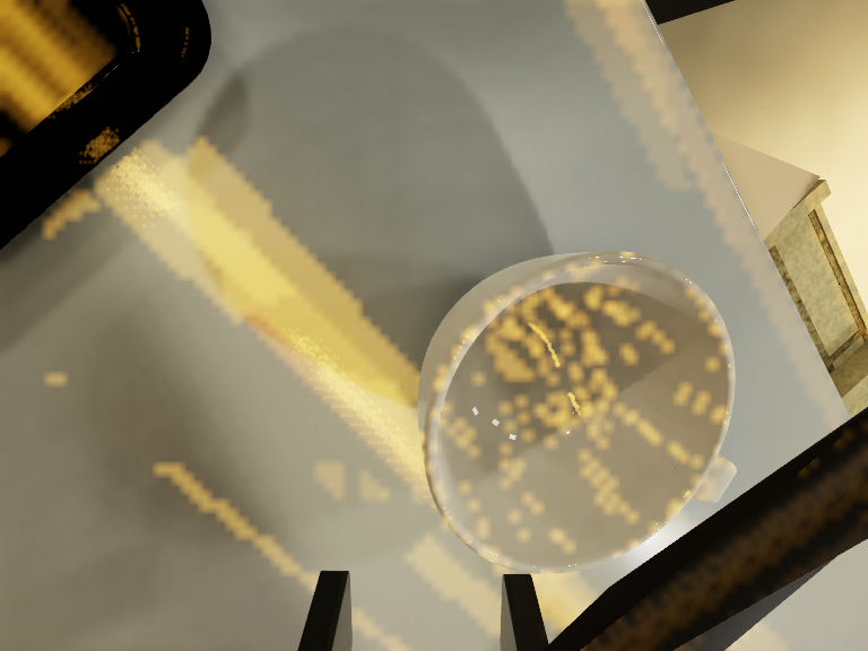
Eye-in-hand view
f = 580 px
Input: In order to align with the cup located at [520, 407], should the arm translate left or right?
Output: right
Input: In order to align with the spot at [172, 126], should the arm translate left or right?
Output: left
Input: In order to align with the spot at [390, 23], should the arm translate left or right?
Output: left
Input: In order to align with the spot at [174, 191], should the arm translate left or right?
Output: left
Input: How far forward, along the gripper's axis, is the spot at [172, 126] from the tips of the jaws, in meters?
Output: 0.071 meters
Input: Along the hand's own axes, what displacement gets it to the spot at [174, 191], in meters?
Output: 0.081 meters left, 0.096 meters up, 0.072 meters forward
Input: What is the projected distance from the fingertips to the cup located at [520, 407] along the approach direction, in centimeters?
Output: 10.1 centimeters
